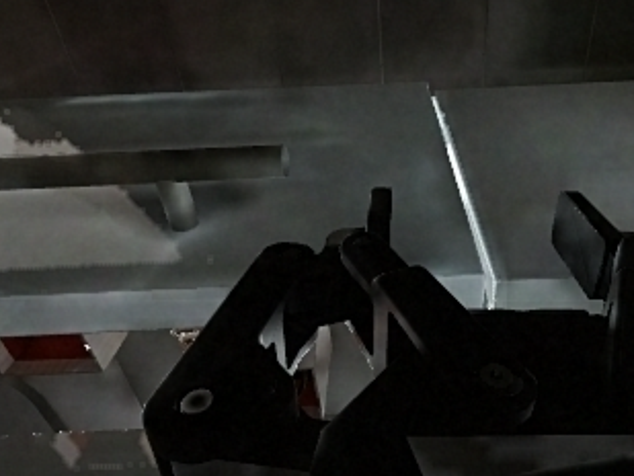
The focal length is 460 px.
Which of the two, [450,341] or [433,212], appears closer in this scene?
[450,341]

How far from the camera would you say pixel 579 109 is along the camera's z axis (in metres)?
0.274

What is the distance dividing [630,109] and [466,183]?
0.154 meters

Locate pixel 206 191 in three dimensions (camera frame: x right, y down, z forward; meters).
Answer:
(-0.048, -0.022, 0.222)

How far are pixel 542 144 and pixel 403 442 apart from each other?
0.706ft

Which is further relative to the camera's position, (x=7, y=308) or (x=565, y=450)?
(x=7, y=308)

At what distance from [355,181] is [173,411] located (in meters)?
0.150

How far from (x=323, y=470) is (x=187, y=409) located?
0.078 feet

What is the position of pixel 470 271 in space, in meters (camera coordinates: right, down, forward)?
(0.052, 0.011, 0.148)

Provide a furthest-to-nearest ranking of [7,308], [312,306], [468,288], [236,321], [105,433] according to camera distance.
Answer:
[105,433]
[7,308]
[468,288]
[312,306]
[236,321]

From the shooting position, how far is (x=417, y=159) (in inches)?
8.87

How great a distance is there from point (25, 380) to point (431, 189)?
1.158 feet

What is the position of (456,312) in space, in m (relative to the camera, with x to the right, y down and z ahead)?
(0.027, 0.014, 0.086)

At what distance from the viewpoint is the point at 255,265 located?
0.381 ft

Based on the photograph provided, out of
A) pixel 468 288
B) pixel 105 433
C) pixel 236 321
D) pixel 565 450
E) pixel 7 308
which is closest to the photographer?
pixel 565 450

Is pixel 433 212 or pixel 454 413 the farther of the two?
pixel 433 212

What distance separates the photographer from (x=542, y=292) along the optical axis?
148mm

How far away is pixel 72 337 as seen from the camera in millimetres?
391

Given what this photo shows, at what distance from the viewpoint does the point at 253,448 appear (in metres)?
0.080

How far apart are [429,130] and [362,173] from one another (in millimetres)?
64

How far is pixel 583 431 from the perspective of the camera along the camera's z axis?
6.7cm

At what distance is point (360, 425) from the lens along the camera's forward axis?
0.075 m

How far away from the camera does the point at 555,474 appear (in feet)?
0.132
